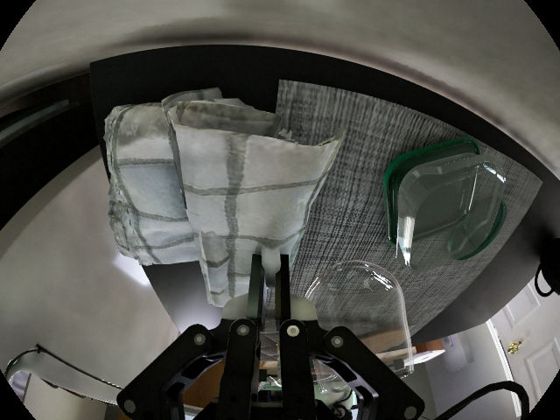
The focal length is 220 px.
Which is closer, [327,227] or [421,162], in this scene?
[421,162]

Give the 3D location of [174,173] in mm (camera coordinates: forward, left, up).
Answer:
(105, 55, 19)

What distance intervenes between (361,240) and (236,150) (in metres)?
0.15

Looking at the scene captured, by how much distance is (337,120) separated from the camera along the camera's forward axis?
0.12 metres

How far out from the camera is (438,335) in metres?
0.41

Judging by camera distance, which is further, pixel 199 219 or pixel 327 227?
pixel 327 227

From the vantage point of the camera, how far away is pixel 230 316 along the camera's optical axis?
0.09m

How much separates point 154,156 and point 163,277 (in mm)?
176

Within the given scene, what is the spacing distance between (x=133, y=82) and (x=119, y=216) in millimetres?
91

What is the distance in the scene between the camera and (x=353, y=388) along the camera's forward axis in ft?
0.25

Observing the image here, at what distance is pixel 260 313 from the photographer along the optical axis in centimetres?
9.1

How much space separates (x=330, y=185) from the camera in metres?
0.15

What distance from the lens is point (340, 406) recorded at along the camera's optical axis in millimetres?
458

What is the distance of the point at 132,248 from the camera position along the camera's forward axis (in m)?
0.14

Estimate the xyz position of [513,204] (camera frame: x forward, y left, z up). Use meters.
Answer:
(0.152, -0.266, 0.006)

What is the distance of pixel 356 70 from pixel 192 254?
170 millimetres

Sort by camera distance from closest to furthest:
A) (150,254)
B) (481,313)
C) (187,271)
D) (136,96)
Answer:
(136,96) → (150,254) → (187,271) → (481,313)
